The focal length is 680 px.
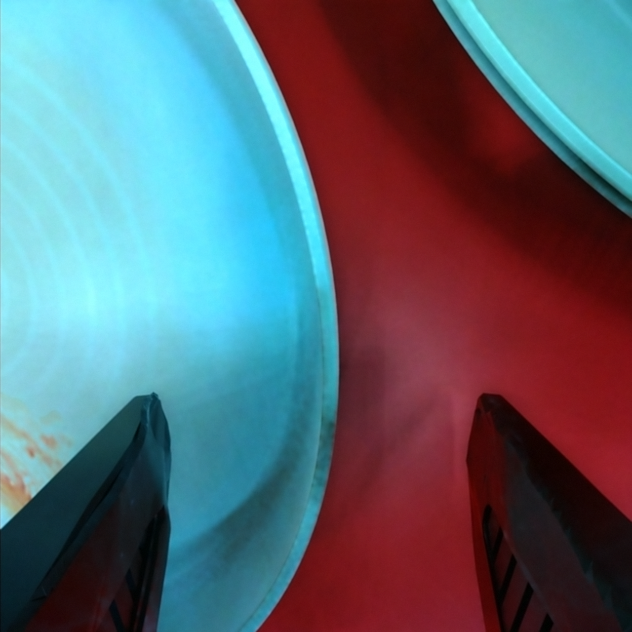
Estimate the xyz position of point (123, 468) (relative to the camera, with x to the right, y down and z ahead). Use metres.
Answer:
(-0.021, 0.017, 0.074)

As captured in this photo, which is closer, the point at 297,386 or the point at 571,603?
the point at 571,603

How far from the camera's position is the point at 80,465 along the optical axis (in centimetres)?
7.4

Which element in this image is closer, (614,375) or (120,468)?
(120,468)

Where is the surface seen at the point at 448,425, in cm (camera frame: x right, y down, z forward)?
(2.3, 1.9, 11.6)

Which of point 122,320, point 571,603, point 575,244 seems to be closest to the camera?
point 571,603

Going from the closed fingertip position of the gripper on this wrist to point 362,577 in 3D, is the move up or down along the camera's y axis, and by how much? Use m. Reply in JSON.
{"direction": "down", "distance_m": 0.037}

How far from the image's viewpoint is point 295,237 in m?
0.11

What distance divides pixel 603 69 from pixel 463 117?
2.3cm

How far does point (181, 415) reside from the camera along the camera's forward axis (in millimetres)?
131

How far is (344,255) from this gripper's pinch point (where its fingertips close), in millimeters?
29

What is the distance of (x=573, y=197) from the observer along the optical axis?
98 millimetres

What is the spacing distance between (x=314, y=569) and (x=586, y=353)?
70mm

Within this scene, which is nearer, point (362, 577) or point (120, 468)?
point (120, 468)

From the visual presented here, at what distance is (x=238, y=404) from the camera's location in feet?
0.41

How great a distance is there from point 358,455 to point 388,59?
6.8cm

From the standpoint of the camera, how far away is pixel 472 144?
0.10 m

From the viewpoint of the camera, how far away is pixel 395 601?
0.13 metres

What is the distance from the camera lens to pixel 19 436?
0.15m

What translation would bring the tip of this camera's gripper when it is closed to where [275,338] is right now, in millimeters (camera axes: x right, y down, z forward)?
(-8, -11, 20)

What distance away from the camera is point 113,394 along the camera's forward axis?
13.6 centimetres

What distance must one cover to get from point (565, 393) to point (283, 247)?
0.168 feet

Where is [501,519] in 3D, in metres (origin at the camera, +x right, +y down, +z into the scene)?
(0.022, 0.024, 0.080)

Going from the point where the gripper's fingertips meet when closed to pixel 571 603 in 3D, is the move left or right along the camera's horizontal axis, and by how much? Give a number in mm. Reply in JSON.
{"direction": "right", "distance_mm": 22}

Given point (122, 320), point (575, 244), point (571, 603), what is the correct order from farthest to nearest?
point (122, 320) → point (575, 244) → point (571, 603)

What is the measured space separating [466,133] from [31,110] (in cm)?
7.7
